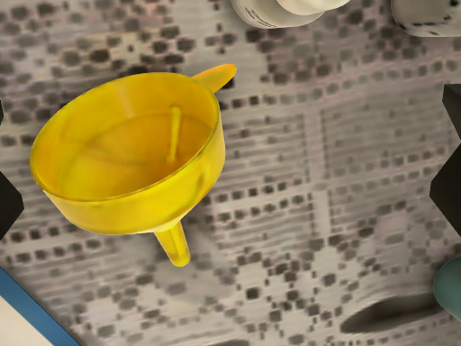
the yellow funnel at pixel (166, 144) left/right from fingers:
0.8 inches to the left
pixel (362, 111) left or right of hand:
Right
left-right and up-down from the gripper's centerline to pixel (162, 336):
0.9 inches to the left, 3.9 inches down
viewer distance to the yellow funnel at pixel (166, 144):
6.6 inches
